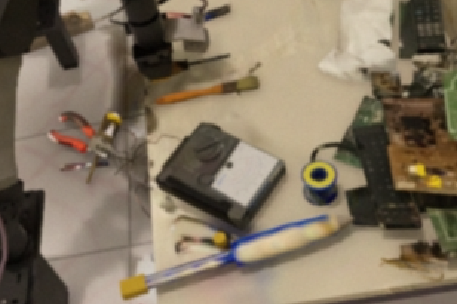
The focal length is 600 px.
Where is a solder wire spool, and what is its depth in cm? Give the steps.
Pixel: (321, 192)
Opposite edges: (317, 160), (321, 206)
Span in the image = √((321 - 317)² + (206 - 160)²) = 46 px
Actual span ≈ 6.7 cm
Depth = focal length × actual span / span in the image = 600 × 6.7 / 46 = 87.4 cm
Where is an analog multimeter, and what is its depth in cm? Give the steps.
Pixel: (190, 171)
Opposite edges: (173, 149), (267, 198)
Span in the image = √((267 - 173)² + (198 - 149)²) = 106 px
Actual span ≈ 16.8 cm
Depth = focal length × actual span / span in the image = 600 × 16.8 / 106 = 95.1 cm
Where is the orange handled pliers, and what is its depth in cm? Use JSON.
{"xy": [95, 146], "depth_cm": 124.8}
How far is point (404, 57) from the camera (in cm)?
101.8
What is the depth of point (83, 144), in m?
1.266
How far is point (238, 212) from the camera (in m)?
0.864
